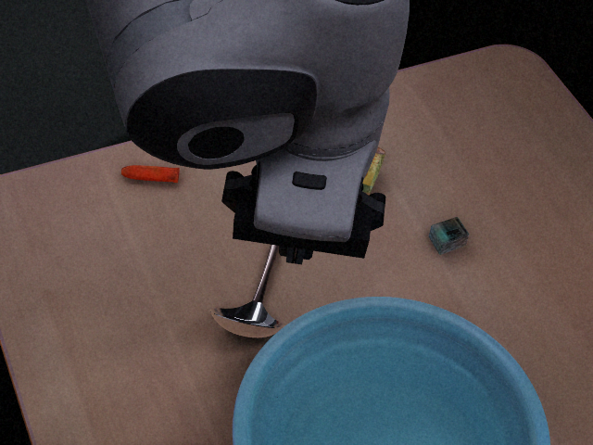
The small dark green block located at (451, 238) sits 110 centimeters from the camera.
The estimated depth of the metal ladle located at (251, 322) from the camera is 104 centimeters.
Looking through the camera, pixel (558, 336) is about 105 centimeters away.
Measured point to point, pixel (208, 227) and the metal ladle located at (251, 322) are 13 centimeters apart.
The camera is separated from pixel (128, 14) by 62 centimeters.
